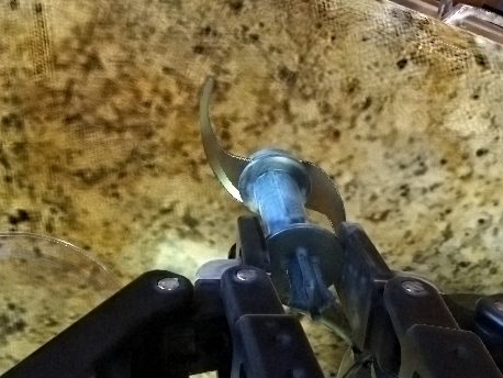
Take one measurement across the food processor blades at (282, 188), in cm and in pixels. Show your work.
Actual size ≈ 3.3 cm
Edge pixels: (247, 207), (321, 168)
Size in pixels = sqrt((321 - 247)^2 + (207 - 168)^2) = 84 px
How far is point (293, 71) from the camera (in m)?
0.247
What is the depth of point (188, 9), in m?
0.236
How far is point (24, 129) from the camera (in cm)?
26.8
